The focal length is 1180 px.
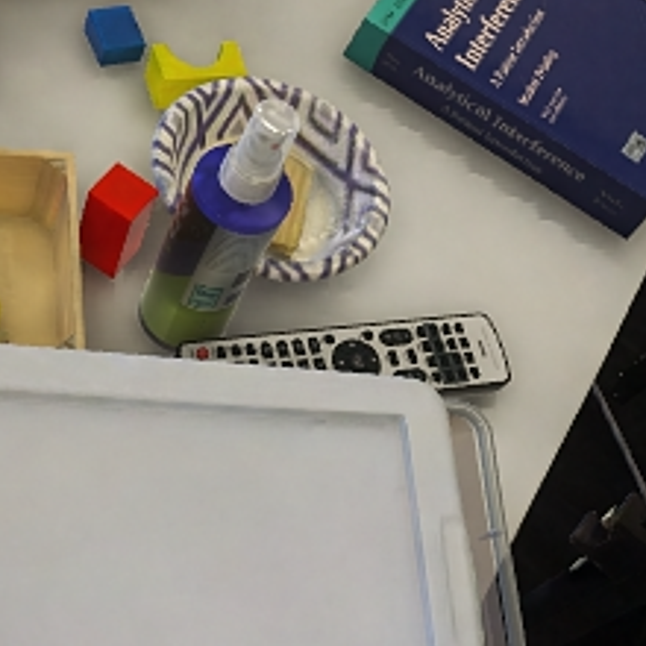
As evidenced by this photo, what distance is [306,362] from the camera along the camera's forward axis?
0.67 m

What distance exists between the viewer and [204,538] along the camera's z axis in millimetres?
498

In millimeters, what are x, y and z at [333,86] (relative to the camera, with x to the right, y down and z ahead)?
(7, -165, 818)

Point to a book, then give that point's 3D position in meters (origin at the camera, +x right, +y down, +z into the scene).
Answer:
[491,74], at (0.116, -0.171, 0.812)

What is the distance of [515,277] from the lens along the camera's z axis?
0.79m

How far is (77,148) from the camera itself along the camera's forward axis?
2.367 ft

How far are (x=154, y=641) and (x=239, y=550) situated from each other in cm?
5.3

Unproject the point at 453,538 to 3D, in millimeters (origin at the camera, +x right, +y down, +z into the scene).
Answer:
(58, 96, 529)

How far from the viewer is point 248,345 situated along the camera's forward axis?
0.66 meters

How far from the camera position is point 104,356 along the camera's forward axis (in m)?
0.52

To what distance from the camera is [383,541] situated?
0.52m

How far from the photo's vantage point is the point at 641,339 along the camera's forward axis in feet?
5.96

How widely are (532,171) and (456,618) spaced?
1.332ft
